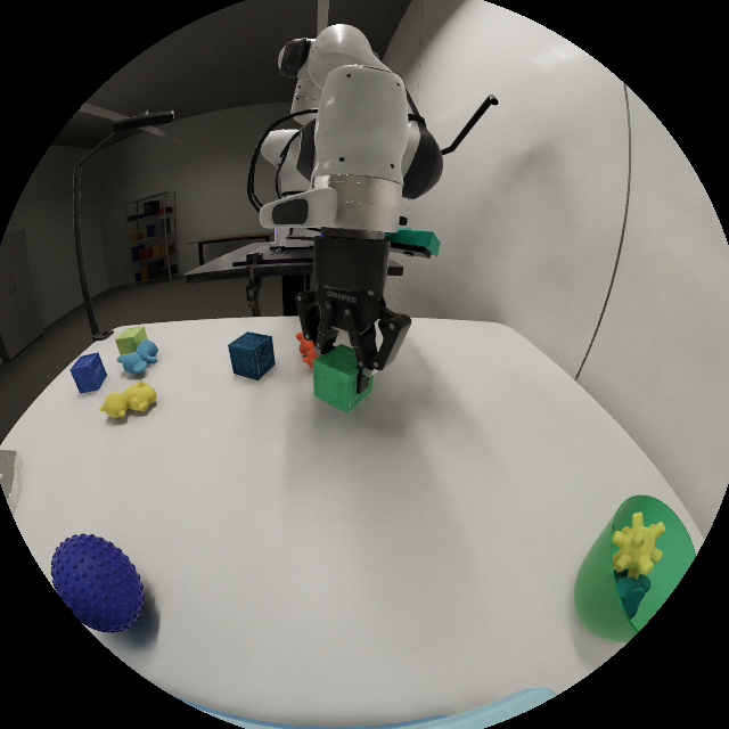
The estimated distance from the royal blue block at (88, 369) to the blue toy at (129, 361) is 9cm.
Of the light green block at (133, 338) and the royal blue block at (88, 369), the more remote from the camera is the light green block.
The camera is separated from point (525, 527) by 20cm.
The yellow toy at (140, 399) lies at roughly 29cm from the camera.
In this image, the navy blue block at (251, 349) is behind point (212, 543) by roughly 20cm.
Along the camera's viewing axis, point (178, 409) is 31cm out.
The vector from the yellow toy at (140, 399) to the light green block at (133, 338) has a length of 19cm.
